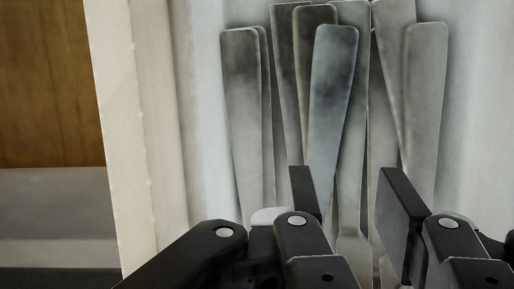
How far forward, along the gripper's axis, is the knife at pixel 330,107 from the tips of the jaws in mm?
Approx. 53 mm.
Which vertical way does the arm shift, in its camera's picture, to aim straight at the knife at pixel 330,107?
Up.
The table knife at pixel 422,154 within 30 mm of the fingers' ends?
No.
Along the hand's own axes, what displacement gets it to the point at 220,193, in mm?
44 mm to the left, 20 mm down, 41 mm forward.
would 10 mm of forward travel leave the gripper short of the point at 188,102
Yes.
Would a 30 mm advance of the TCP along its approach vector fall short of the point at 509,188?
No.
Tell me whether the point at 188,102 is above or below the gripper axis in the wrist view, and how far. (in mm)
26 mm up.
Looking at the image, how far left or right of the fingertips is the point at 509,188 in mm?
66 mm to the right.
